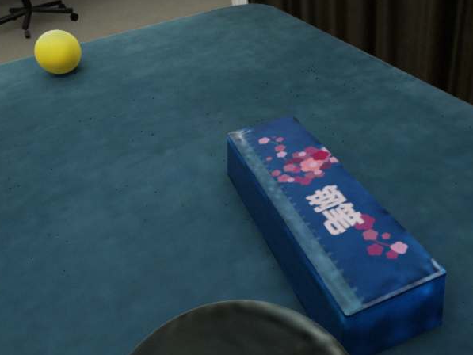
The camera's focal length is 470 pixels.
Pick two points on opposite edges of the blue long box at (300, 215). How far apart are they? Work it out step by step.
Physical size: about 15.8 cm
Edge pixels: (227, 141), (418, 335)
Apparent size = sqrt((418 - 227)^2 + (335 - 141)^2) = 272 px
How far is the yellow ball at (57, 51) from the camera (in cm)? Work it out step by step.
Physical size: about 4.9 cm
Edge pixels: (42, 67), (73, 36)
Apparent size = sqrt((73 - 42)^2 + (67 - 36)^2) = 44 px
Distance = focal length * physical size / apparent size = 470 * 4.9 / 44 = 52.3 cm
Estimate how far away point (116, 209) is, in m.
0.323
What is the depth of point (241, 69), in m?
0.499
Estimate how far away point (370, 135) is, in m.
0.362
